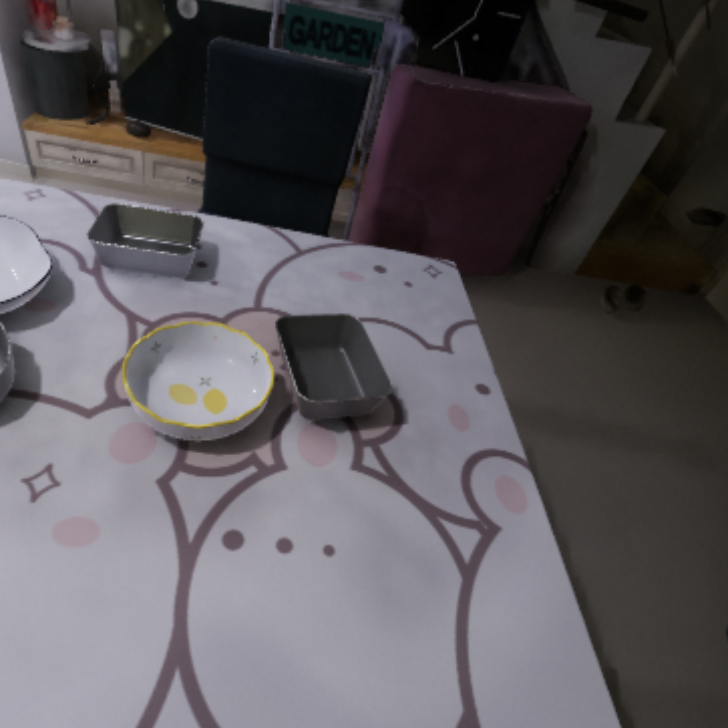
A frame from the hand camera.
- distance between the yellow rimmed bowl at (177, 383) and the point at (192, 483): 12.1 centimetres
- lens-to-yellow rimmed bowl at (177, 383) distance: 49.0 centimetres
- the point at (461, 546) z-depth: 44.6 centimetres
- camera proximity the dark grey rectangular tray at (324, 362) vs the point at (51, 558): The point at (51, 558)
- dist the dark grey rectangular tray at (324, 362) to the point at (477, 125): 149.8 centimetres
